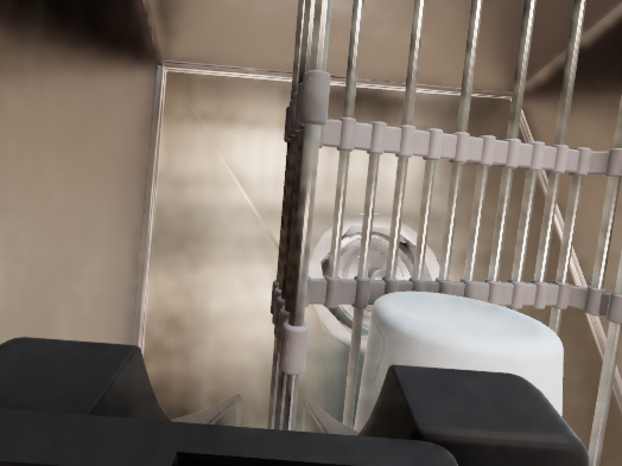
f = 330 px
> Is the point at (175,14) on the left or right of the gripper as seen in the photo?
With the gripper as reference, the point at (175,14) sits to the left.
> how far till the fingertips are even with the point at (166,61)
The fingertips would come level with the point at (166,61) after a forward move of 20.2cm.
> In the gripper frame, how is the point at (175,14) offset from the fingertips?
The fingertips will meet the point at (175,14) after a gripper-frame move of 8.3cm left, 17.8cm up and 17.3cm forward.
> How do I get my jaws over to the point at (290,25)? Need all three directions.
In the end effector's own frame, reaching the point at (290,25) takes a move of 0.2cm right, 17.3cm up and 18.9cm forward.
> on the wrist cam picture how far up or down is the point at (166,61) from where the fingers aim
In the gripper frame, the vertical correction needed to align with the point at (166,61) is 14.9cm up.
